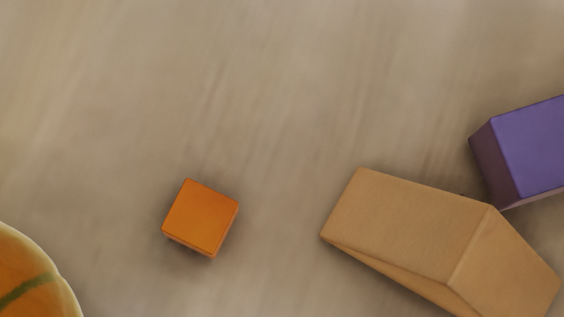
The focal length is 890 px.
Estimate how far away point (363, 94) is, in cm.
40.7
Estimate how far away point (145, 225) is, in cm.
40.2
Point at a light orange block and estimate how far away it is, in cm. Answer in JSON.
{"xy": [407, 246], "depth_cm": 36.1}
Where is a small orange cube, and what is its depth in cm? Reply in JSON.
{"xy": [205, 221], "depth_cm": 37.7}
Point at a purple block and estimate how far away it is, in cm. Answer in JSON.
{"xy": [507, 152], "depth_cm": 36.3}
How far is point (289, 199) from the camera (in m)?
0.401
